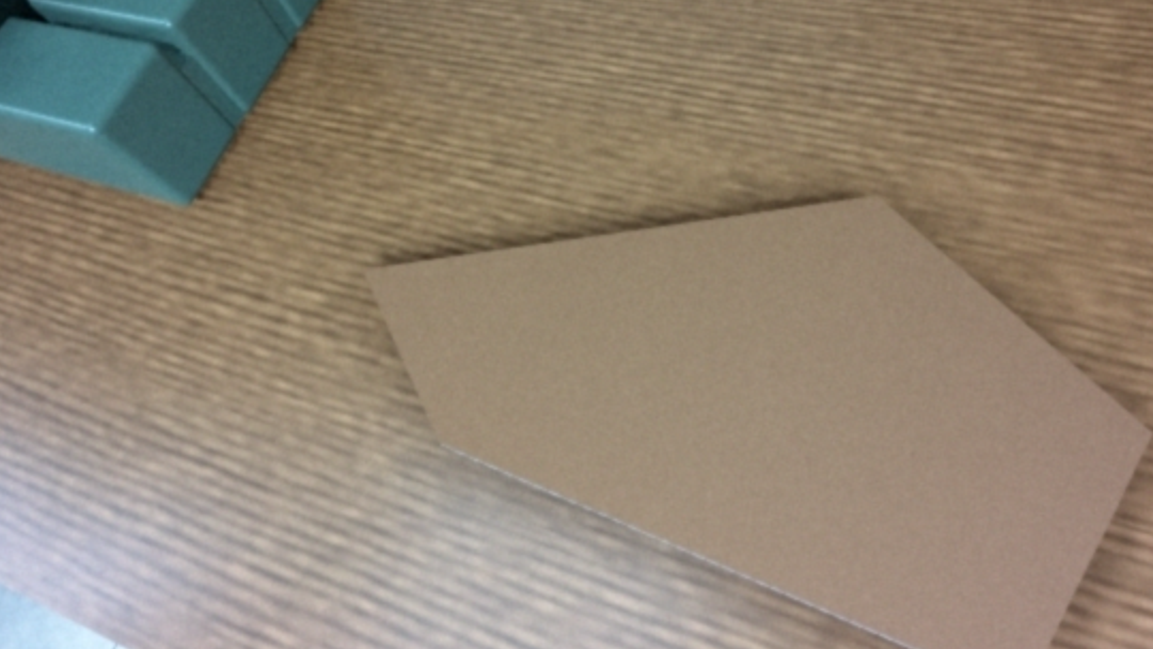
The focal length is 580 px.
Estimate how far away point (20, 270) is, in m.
0.107
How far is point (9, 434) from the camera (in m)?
0.094
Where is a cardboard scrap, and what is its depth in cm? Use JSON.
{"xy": [782, 366], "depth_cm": 7.6}
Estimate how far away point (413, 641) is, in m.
0.075
